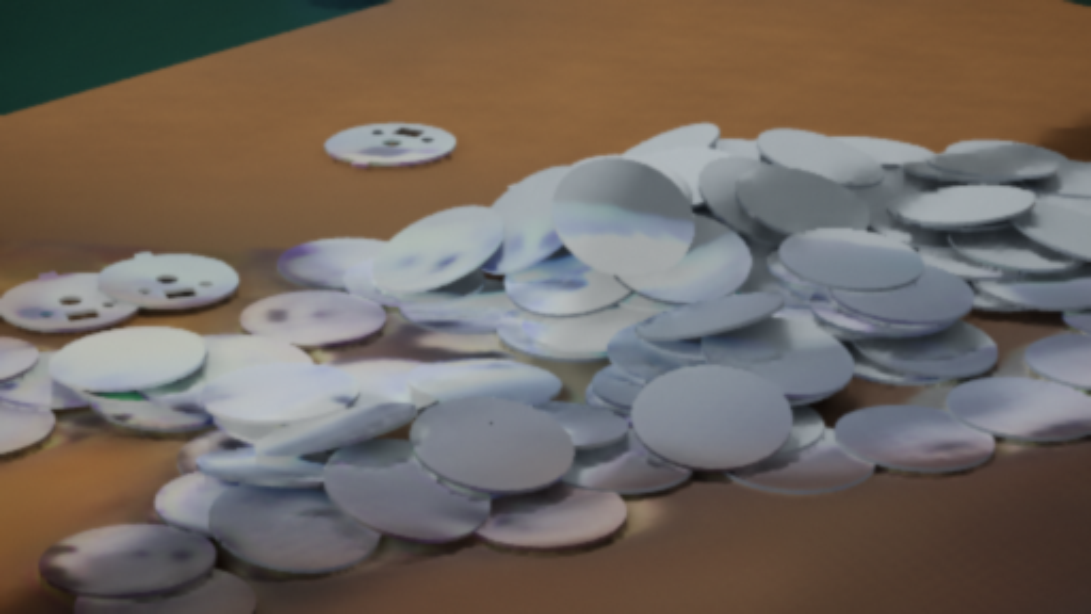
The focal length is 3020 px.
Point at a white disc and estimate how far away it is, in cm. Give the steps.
Pixel: (94, 566)
Opposite edges: (38, 561), (215, 561)
Size in pixels = 215 - 38 = 177 px
Physical size ≈ 5.4 cm
Distance from the camera = focal length × physical size / size in pixels = 3020 × 5.4 / 177 = 92.1 cm
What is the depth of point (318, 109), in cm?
134.4
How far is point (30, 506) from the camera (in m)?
0.959
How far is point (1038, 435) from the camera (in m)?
1.010
